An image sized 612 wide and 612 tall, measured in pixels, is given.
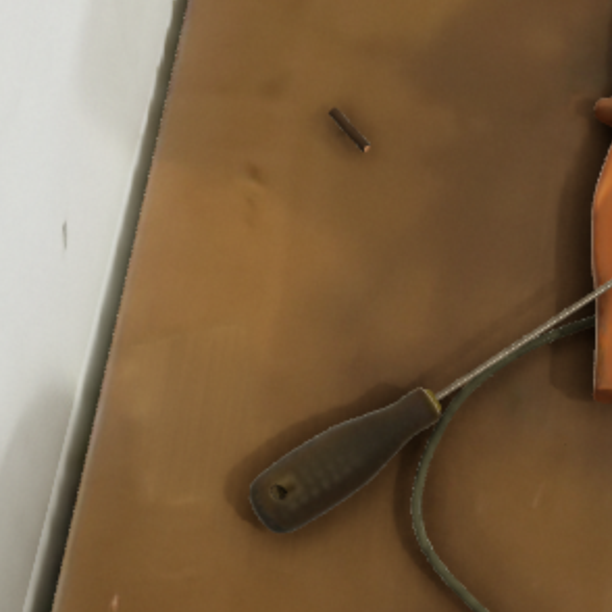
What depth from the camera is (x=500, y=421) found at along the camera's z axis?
30.06 inches

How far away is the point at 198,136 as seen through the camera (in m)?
0.812

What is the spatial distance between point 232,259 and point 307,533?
0.386 feet

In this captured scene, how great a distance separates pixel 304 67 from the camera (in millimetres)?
820

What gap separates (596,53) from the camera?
0.816m

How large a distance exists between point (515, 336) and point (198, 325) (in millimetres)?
125

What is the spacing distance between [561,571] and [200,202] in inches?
8.14

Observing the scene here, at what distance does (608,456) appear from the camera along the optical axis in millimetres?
757

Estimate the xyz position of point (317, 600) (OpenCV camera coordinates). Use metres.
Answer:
(0.004, 0.111, 0.743)

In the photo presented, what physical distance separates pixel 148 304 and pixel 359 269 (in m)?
0.086

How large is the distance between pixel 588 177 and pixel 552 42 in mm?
62

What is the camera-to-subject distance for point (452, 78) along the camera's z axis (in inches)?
32.09

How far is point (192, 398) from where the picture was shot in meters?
0.773

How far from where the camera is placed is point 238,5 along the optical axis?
83.2 centimetres

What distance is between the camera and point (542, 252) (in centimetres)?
78.7

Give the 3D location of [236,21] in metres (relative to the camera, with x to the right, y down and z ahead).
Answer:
(-0.030, -0.120, 0.829)

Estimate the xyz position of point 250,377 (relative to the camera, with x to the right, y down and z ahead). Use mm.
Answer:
(-22, 28, 775)

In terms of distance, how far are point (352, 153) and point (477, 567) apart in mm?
178
